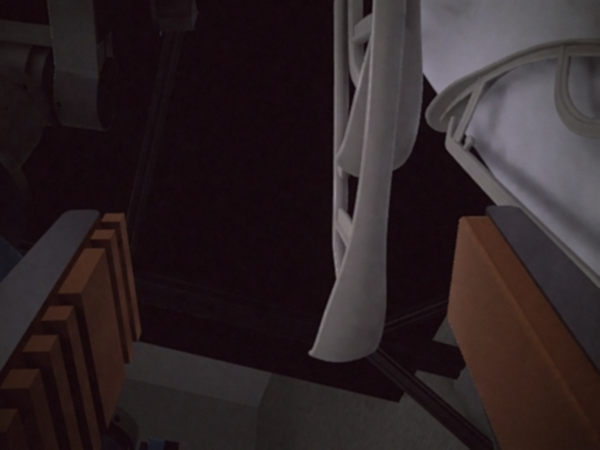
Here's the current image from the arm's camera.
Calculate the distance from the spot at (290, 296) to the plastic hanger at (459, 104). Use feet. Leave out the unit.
4.8

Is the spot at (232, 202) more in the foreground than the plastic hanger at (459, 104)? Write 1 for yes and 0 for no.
0

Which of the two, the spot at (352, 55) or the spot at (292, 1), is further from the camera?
spot at (292, 1)

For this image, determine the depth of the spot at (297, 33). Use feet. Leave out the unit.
5.0

